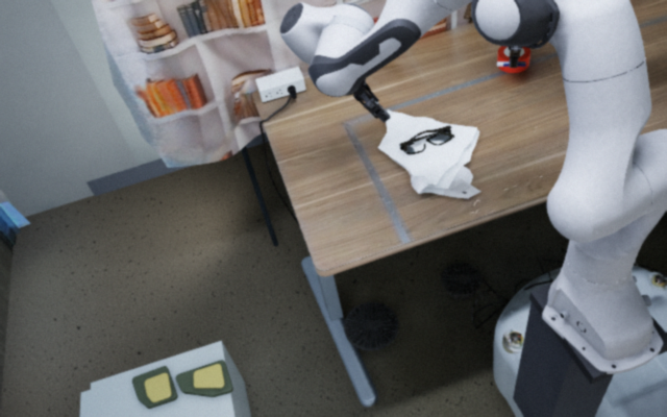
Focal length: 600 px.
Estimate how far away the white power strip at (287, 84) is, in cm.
172.3
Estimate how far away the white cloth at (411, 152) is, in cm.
154.8
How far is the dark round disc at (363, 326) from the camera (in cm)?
211.1
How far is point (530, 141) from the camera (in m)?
1.52
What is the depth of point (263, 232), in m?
2.59
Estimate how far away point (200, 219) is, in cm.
269.2
